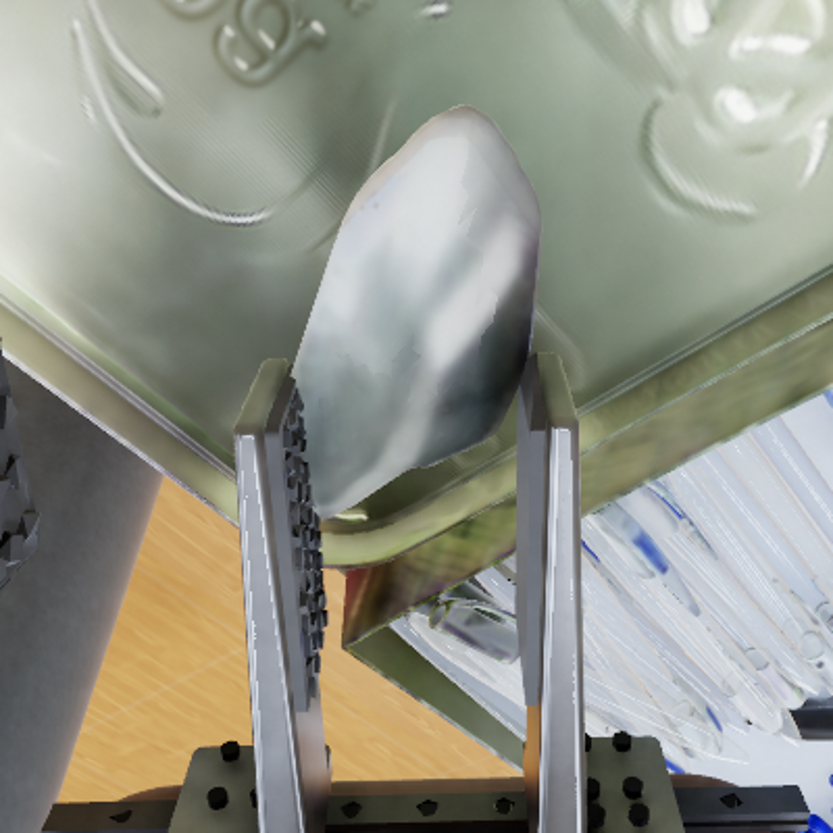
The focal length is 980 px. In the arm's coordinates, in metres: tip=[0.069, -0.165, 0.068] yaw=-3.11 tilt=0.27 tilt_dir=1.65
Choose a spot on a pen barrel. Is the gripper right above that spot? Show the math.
Pen barrel: pixel (811, 496)
Spot straight below the gripper: (460, 177)
Gap right in the image ≈ 0.099 m
Gap up in the image ≈ -0.136 m
Image right, in the arm's axes = (cos(yaw), sin(yaw)) = (cos(-3.11), sin(-3.11)) = (-1.000, -0.032)
Image up, in the arm's axes = (-sin(yaw), cos(yaw)) = (0.032, -1.000)
Move = gap right × image right + gap up × image up = 0.099 × (-1.000, -0.032) + (-0.136) × (0.032, -1.000) = (-0.103, 0.133) m
Target = tip + move = (0.069, -0.165) + (-0.103, 0.133) = (-0.034, -0.032) m
Distance to move = √((-0.103)² + 0.133²) = 0.168 m
Lined up (within 0.02 m)? 0.168 ≥ 0.02, so no
